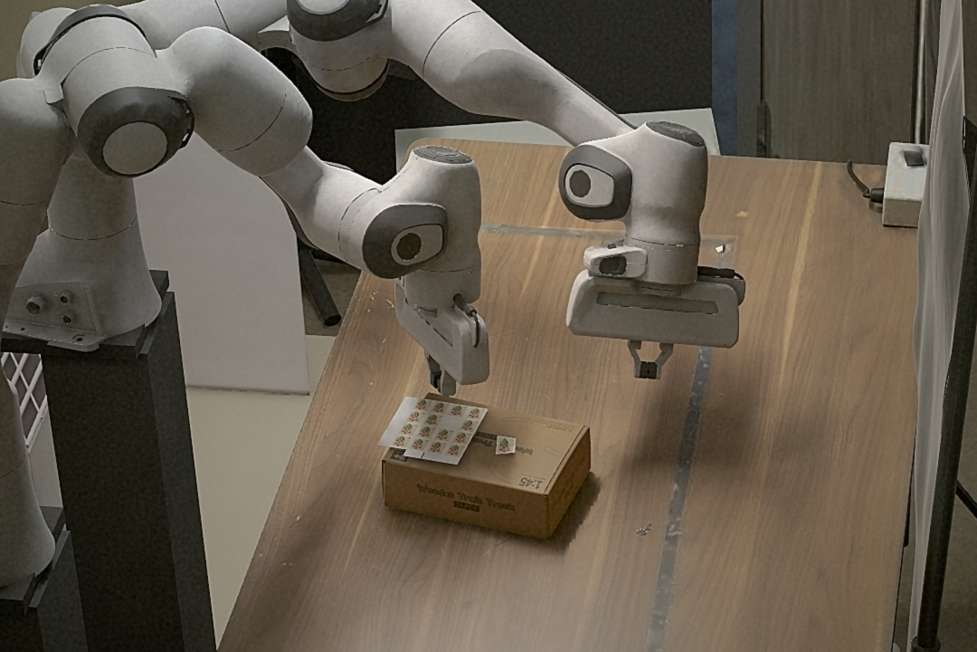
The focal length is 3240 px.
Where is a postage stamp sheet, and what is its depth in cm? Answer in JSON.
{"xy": [441, 429], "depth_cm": 378.9}
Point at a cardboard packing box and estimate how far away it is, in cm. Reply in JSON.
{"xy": [561, 446], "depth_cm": 375.9}
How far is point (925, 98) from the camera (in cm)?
446.2
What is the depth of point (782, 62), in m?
5.71
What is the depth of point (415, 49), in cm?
386.7
